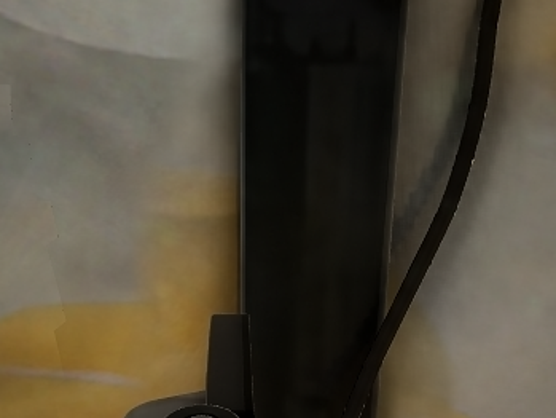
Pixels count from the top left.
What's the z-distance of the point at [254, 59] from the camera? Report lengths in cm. ~26 cm
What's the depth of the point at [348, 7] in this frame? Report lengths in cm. ~25 cm
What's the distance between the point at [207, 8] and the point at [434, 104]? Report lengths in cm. ~8 cm
